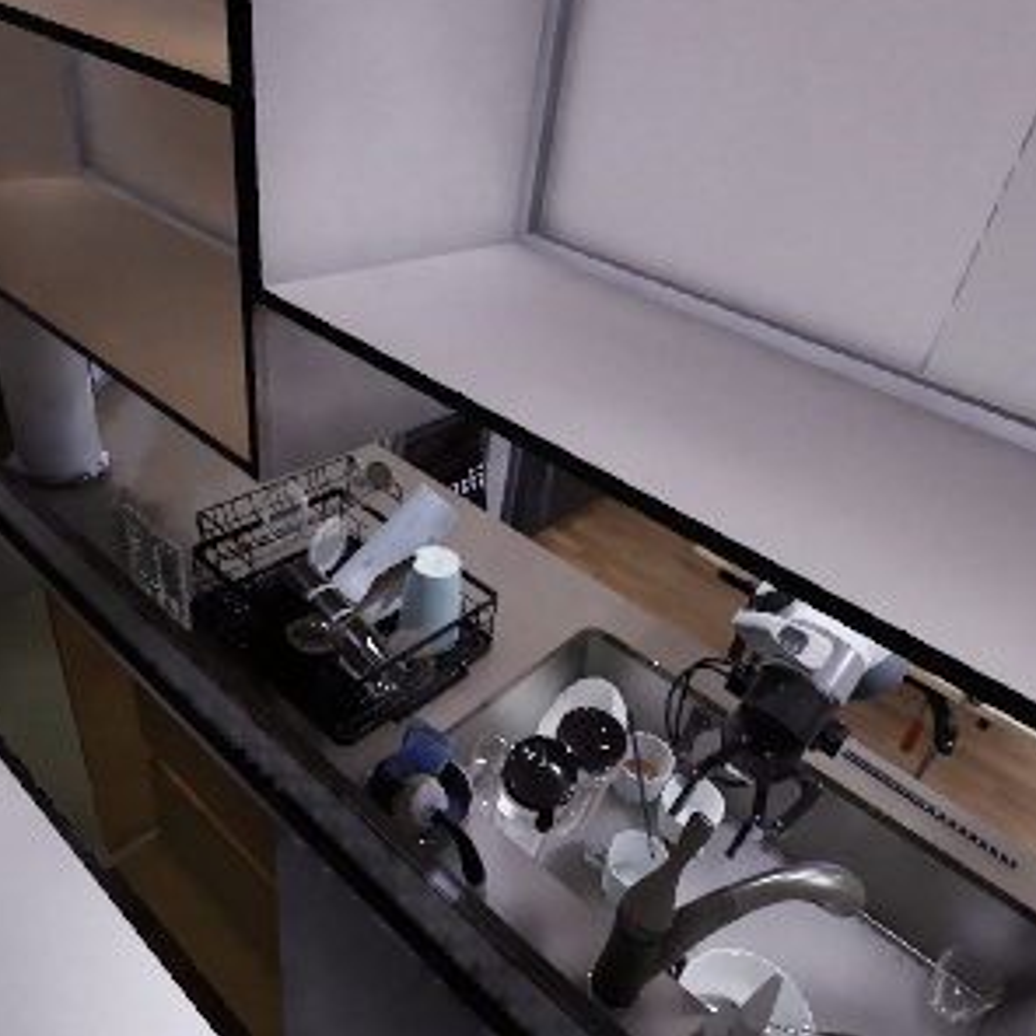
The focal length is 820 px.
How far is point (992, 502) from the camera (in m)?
0.515
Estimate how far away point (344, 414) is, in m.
0.771
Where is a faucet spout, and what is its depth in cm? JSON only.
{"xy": [687, 932], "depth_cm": 77.4}
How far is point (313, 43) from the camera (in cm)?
56.1
